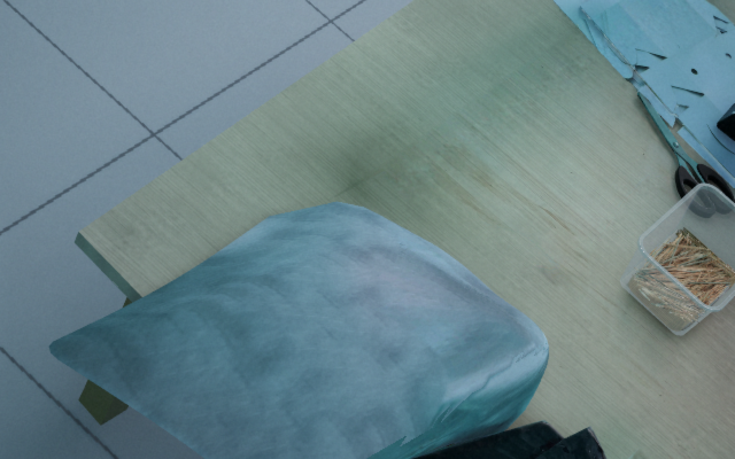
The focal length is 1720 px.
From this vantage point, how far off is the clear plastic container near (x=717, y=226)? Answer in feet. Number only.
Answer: 6.7
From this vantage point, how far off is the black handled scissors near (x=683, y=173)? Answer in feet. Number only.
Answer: 7.0
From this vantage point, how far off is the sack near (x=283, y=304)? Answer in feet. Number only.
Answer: 5.4
